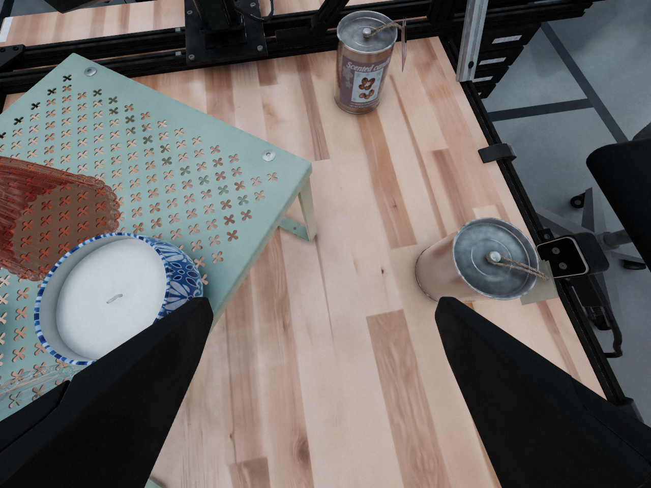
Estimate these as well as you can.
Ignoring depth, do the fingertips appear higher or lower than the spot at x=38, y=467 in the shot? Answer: Higher.
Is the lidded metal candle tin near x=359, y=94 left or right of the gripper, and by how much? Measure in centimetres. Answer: Right: 4.9 cm.
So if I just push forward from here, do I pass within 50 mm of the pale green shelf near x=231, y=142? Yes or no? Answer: No.
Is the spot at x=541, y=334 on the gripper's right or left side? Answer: Right.
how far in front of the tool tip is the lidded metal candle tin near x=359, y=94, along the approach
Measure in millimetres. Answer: 332 mm.
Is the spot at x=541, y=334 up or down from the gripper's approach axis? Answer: Down.
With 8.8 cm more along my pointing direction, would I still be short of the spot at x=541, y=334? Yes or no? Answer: Yes.
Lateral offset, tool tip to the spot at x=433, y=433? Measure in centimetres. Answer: Right: 11.5 cm.
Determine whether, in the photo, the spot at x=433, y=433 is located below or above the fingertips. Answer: Below.
